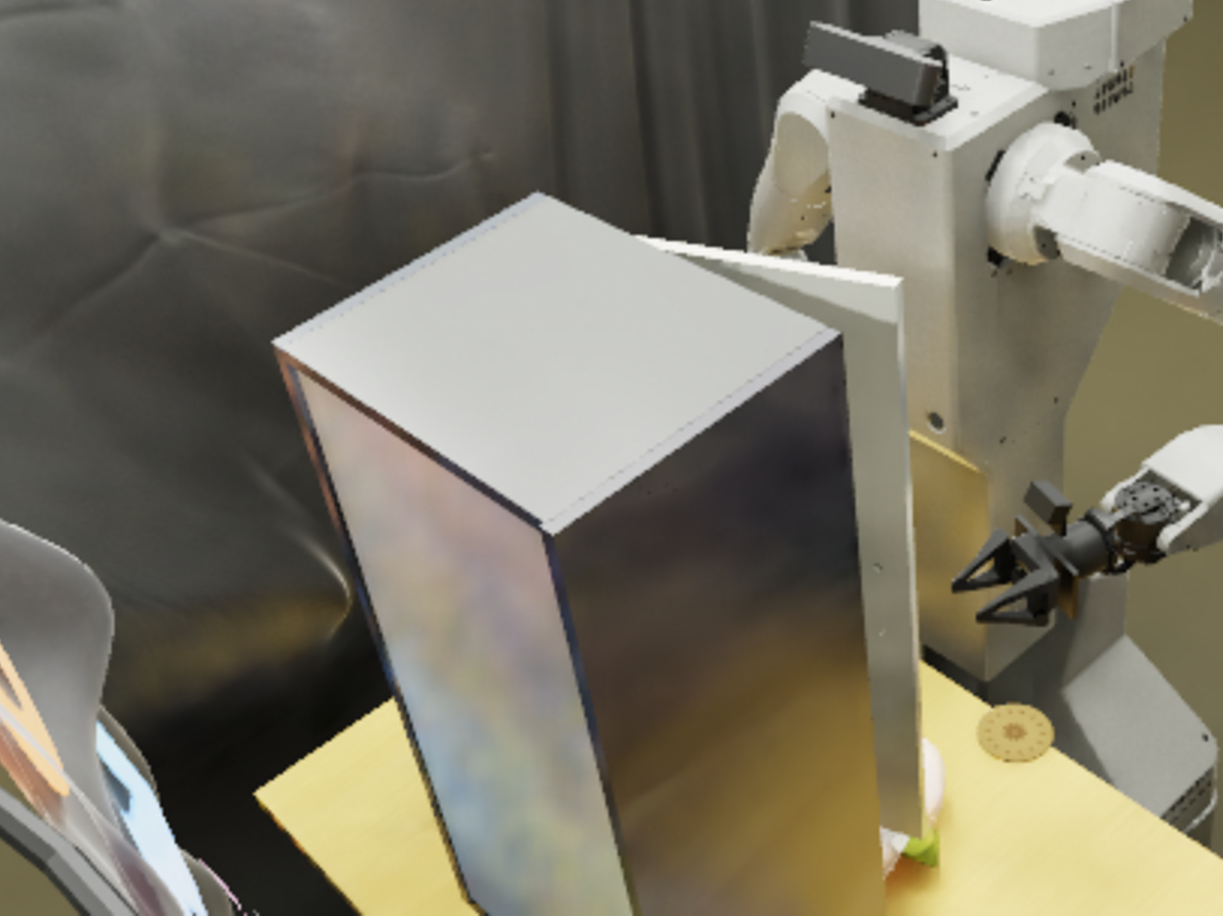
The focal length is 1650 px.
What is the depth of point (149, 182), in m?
2.184
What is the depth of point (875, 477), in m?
1.572
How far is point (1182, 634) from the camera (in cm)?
325.1
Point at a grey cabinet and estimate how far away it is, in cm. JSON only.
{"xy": [682, 441], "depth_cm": 125.3}
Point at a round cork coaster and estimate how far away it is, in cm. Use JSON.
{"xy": [1034, 733], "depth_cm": 215.1}
